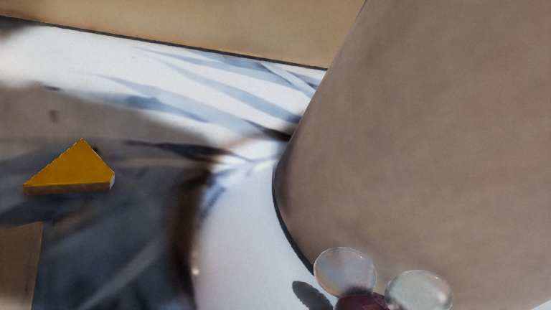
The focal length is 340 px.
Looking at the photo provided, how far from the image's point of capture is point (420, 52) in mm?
65

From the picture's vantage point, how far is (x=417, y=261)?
78mm

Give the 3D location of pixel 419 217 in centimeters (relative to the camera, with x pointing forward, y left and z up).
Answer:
(7.3, -3.1, -1.4)

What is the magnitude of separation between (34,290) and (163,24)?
0.409ft

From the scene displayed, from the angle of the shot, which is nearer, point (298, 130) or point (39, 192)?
point (39, 192)

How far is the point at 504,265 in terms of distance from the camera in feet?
0.234

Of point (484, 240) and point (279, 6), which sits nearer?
point (484, 240)

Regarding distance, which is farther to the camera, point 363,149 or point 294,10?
point 294,10

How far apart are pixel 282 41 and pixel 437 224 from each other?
14.0 centimetres

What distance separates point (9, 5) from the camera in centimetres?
13.4

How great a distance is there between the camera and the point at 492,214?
66mm

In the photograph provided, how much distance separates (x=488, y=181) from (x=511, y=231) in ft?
0.040

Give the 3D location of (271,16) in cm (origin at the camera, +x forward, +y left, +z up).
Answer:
(17.2, 0.2, 7.1)

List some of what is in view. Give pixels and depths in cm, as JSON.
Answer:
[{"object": "yellow triangle", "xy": [54, 179], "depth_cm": 8.9}]

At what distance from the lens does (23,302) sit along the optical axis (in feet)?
0.228

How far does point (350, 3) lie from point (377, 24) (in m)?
0.120

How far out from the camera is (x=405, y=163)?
0.071 meters

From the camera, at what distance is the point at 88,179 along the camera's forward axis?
92 mm
